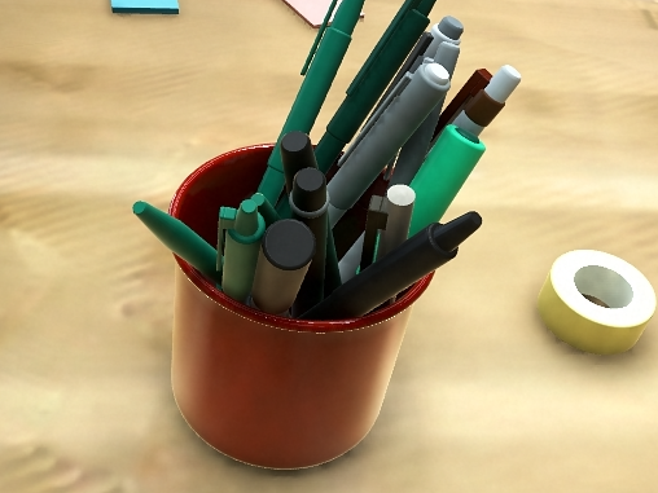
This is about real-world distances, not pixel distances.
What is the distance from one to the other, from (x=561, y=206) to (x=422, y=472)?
7.08 inches

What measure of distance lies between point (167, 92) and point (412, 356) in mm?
202

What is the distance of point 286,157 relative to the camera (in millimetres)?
221

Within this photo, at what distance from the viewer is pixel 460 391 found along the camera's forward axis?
34.3 cm

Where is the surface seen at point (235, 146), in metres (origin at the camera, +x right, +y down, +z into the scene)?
(-0.046, -0.049, 0.434)

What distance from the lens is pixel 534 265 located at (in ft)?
1.32

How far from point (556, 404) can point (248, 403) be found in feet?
0.44

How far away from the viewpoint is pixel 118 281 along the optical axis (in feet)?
1.17

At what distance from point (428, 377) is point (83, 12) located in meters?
0.30

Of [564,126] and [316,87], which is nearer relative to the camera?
[316,87]

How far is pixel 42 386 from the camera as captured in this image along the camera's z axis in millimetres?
315

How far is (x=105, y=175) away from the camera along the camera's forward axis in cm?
40.4

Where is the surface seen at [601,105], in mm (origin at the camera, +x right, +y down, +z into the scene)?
(157, -81, 513)

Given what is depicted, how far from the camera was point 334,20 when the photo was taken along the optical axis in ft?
0.95

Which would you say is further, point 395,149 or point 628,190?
point 628,190

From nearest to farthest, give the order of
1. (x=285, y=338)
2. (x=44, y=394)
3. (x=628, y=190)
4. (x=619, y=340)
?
1. (x=285, y=338)
2. (x=44, y=394)
3. (x=619, y=340)
4. (x=628, y=190)

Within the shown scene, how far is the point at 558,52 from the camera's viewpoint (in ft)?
1.81
